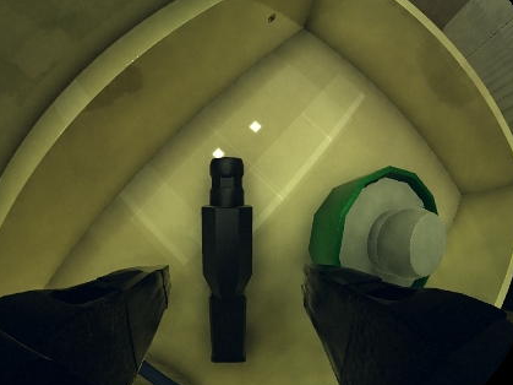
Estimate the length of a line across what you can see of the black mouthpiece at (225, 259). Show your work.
Real span ~ 2.0 cm
Edge pixels: (202, 259), (252, 259)
Span in the image = 252 - 202 = 50 px
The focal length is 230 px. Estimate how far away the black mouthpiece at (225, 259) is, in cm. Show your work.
Depth = focal length * real span / span in the image = 230 * 2.0 / 50 = 9.2 cm
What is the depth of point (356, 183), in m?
0.081
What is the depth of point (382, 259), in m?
0.068
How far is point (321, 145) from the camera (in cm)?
11.1
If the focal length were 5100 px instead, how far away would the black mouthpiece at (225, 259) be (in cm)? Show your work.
Depth = focal length * real span / span in the image = 5100 * 2.0 / 50 = 204.0 cm
